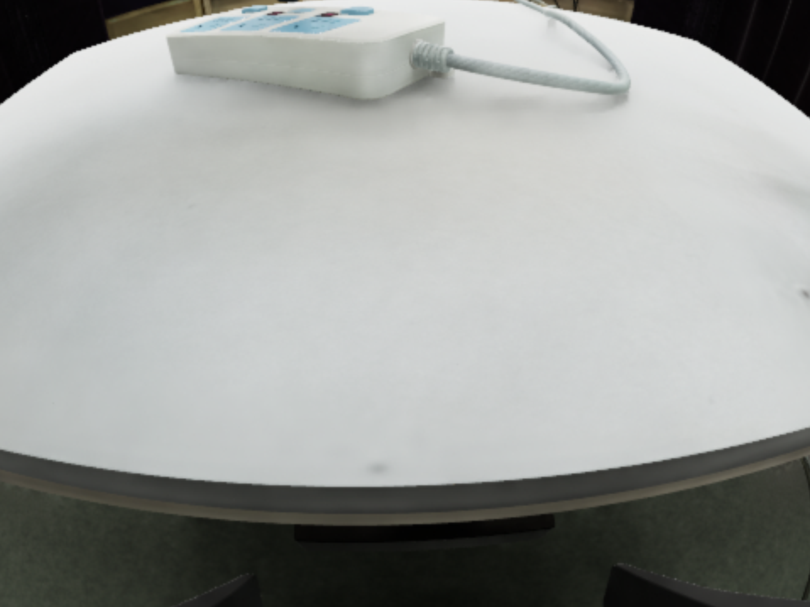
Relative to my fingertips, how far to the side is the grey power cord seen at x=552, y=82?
2.2 inches to the right, more or less.
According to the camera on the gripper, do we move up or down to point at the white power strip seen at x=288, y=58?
Nudge it up.
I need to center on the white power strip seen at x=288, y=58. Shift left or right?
Left!
